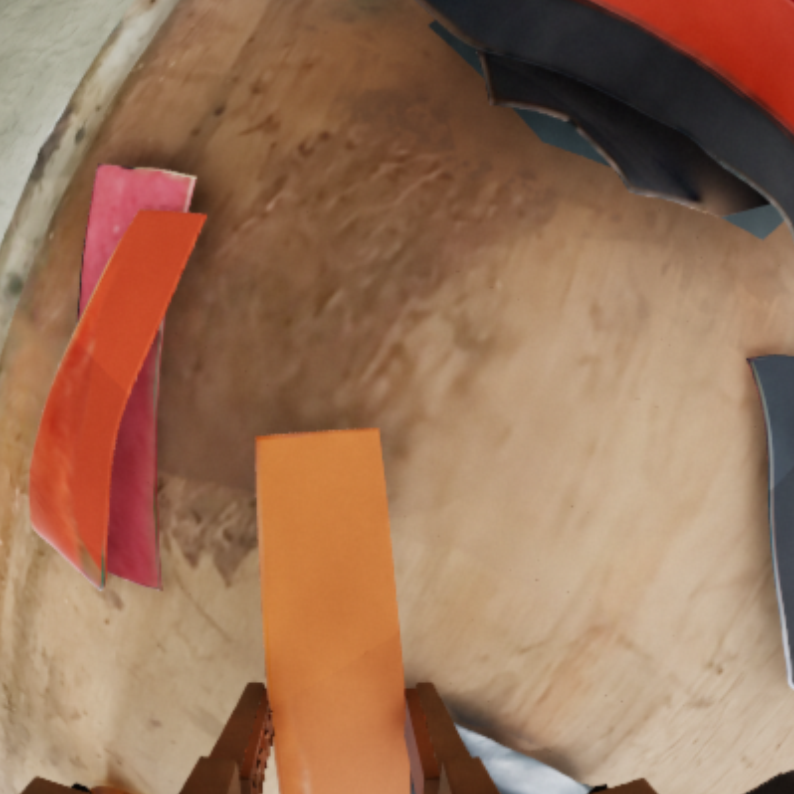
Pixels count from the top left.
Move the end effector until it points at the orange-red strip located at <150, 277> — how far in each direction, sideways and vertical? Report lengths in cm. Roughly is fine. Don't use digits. Six centimetres left, twelve centimetres up
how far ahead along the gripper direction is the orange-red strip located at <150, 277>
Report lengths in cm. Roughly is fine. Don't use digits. Three centimetres
